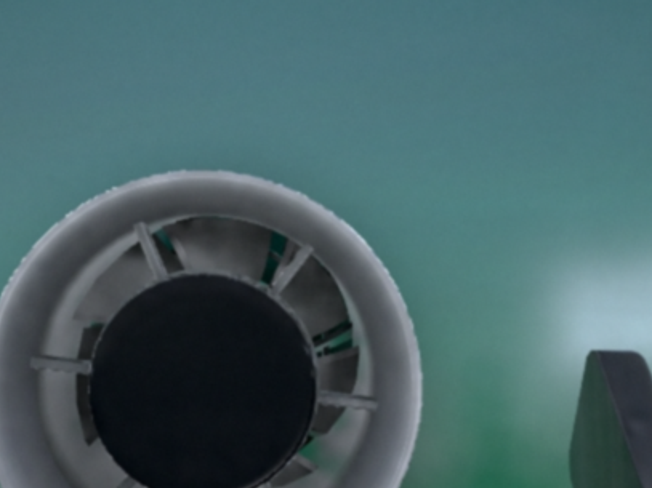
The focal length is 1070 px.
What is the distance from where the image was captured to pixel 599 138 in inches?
7.92

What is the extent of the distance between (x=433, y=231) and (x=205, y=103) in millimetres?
50

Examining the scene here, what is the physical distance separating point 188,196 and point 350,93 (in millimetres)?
71

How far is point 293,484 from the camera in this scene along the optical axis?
0.17m

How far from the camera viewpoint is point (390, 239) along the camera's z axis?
200 mm

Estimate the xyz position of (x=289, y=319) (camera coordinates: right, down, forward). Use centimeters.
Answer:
(-0.5, 1.0, 14.1)

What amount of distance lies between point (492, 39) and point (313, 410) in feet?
0.31

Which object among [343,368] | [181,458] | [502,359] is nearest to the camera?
[181,458]

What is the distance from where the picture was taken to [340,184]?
201mm

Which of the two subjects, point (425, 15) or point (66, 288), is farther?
point (425, 15)

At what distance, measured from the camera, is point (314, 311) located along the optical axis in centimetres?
17.3

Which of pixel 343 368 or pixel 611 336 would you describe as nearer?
pixel 343 368

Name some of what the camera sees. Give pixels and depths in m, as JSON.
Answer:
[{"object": "grey fan", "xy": [154, 424], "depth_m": 0.140}]

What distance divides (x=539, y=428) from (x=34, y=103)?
113mm

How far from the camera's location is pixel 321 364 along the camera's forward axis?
164 mm

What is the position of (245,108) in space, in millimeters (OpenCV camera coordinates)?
(-15, -26, 204)

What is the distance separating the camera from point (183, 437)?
14.0 cm

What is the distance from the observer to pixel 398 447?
0.14 m
